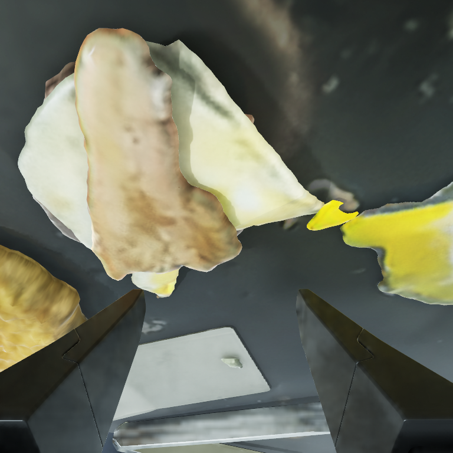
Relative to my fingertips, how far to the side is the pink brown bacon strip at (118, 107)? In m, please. The side offset from the fingertips to the pink brown bacon strip at (118, 107) works out to 0.031 metres to the left.
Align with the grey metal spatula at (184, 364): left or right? Horizontally, the grey metal spatula at (184, 364) is offset from the gripper to the left.
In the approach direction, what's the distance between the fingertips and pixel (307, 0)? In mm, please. Depth-wise, along the approach, pixel (307, 0) lies in front of the fingers by 28 millimetres.
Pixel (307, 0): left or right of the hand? Relative to the end effector, pixel (307, 0) falls on the right.
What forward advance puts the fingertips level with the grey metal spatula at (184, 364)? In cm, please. The forward offset of the grey metal spatula at (184, 364) from the gripper's fingertips along the gripper's axis is 7.8 centimetres.
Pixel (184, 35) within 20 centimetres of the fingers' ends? yep
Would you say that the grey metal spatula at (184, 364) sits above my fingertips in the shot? Nope.
